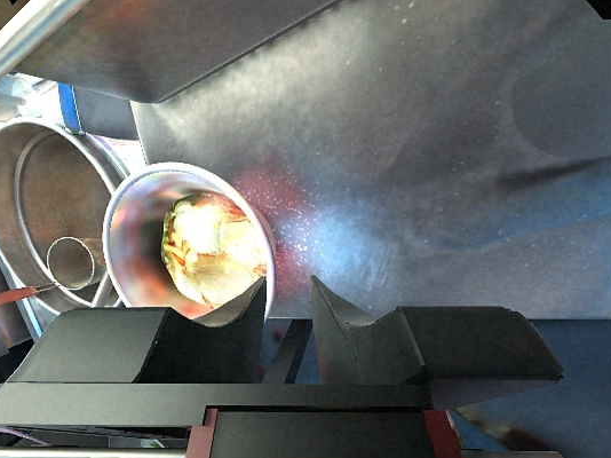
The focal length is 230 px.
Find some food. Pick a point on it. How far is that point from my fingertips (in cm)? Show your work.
Where the fingertips would meet: at (287, 273), depth ≈ 14.6 cm
Food: at (199, 231), depth ≈ 20.5 cm
Ahead = object depth − fingertip depth = 20.5 − 14.6 = 5.9 cm
Right of the fingertips ≈ -7.8 cm
Down from the fingertips ≈ -3.2 cm
Distance = √(ahead² + right² + down²) = √(5.9² + (-7.8)² + (-3.2)²) = 10.3 cm
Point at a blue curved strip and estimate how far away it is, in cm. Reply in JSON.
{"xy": [64, 100], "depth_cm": 39.0}
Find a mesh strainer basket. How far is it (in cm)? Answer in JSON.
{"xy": [63, 269], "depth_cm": 61.4}
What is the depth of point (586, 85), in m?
0.16
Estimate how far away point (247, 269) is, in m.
0.21
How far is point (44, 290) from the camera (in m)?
0.56
